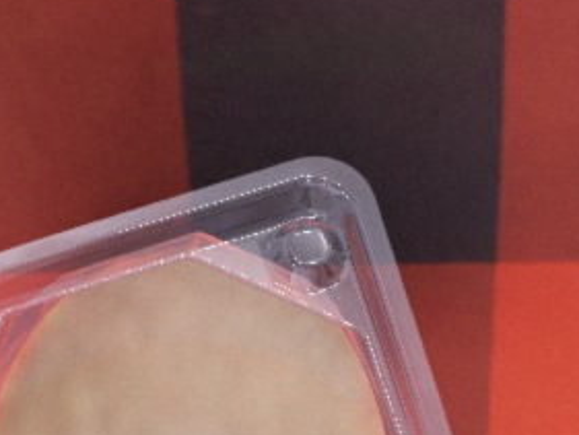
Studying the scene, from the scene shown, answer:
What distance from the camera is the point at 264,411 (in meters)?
0.107

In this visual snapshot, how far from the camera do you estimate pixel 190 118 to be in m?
0.144

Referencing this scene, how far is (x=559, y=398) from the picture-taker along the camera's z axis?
6.34 inches

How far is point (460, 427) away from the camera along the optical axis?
16.3 centimetres

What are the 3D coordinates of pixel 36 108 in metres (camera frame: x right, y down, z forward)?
(-0.032, -0.014, 0.144)

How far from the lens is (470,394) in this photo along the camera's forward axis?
0.161 meters

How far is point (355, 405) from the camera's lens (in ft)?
0.383

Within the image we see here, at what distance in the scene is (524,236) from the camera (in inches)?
5.95

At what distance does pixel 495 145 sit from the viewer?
0.479 feet

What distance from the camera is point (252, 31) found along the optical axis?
140 millimetres

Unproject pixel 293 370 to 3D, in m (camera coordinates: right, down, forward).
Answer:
(0.000, 0.015, 0.113)
